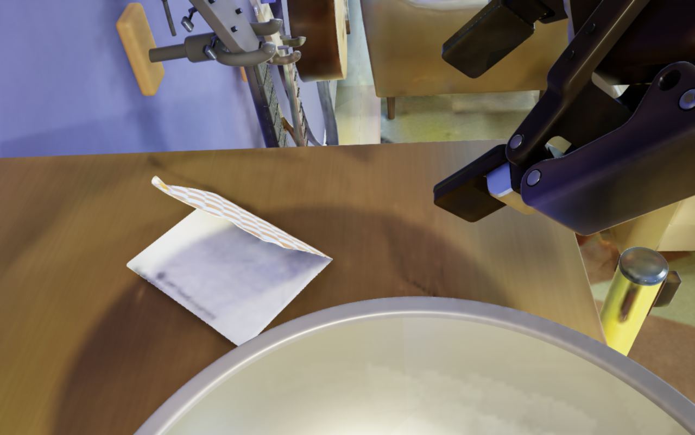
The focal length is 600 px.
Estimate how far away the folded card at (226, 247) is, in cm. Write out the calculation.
Real size ≈ 6.2 cm
Opposite edges: (191, 311), (247, 211)
Size in pixels = √((247 - 191)² + (311 - 211)²) = 115 px
Distance from the camera = focal length × real size / size in pixels = 600 × 6.2 / 115 = 32.3 cm
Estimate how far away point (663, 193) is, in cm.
16.2
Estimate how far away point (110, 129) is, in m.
0.695
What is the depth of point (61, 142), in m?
0.595
